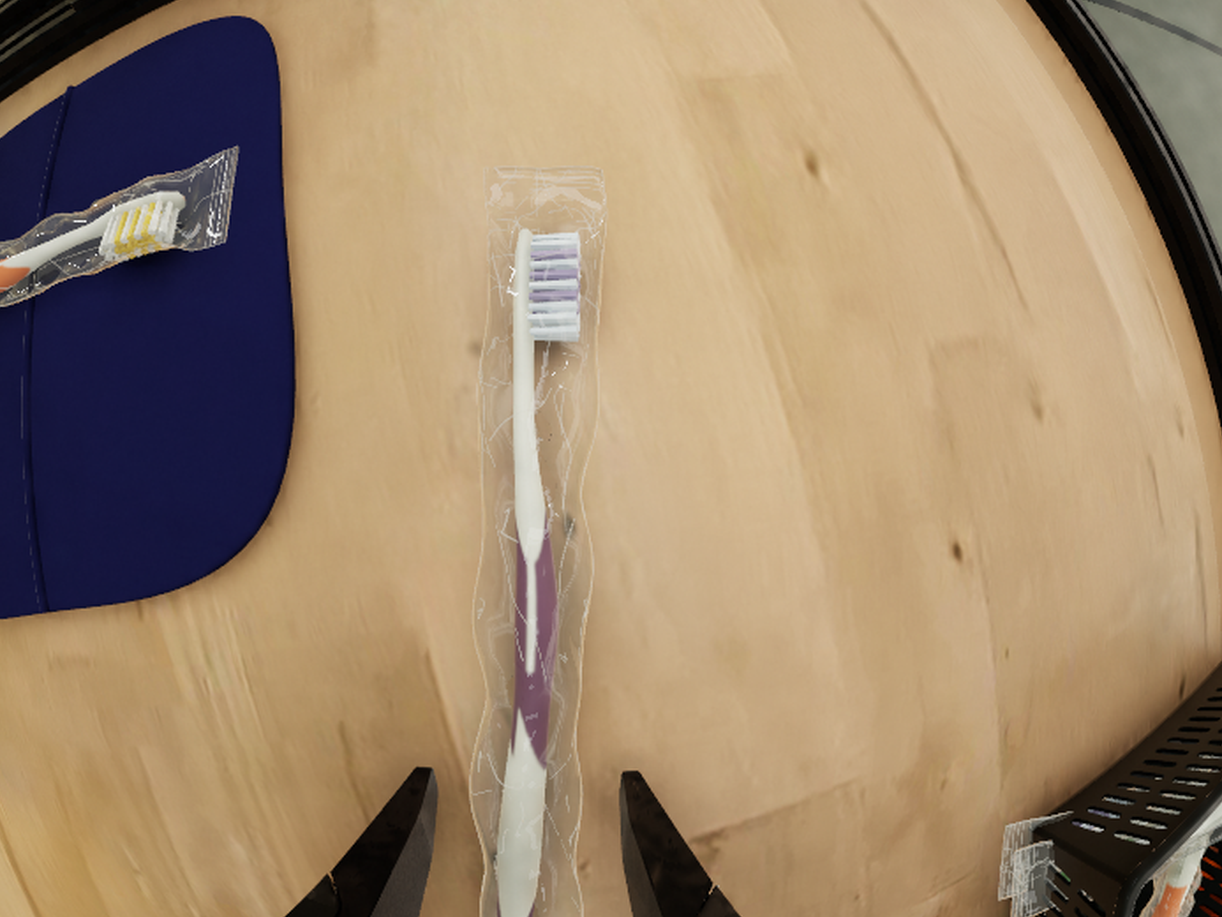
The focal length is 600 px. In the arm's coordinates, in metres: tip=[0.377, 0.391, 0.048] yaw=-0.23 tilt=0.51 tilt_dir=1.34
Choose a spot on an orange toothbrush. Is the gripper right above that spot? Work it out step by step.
Orange toothbrush: pixel (25, 267)
Spot straight below the gripper: (530, 765)
Error right in the picture ≈ -0.154 m
Error up in the picture ≈ 0.122 m
Picture right, in the arm's axes = (cos(yaw), sin(yaw)) = (cos(-0.23), sin(-0.23)) = (0.974, -0.228)
Picture up, in the arm's axes = (-sin(yaw), cos(yaw)) = (0.228, 0.974)
Move = error right × picture right + error up × picture up = -0.154 × (0.974, -0.228) + 0.122 × (0.228, 0.974) = (-0.122, 0.154) m
Target = tip + move = (0.377, 0.391) + (-0.122, 0.154) = (0.255, 0.545) m
Distance to move = √((-0.122)² + 0.154²) = 0.196 m
Lined up (within 0.02 m)? 0.196 ≥ 0.02, so no
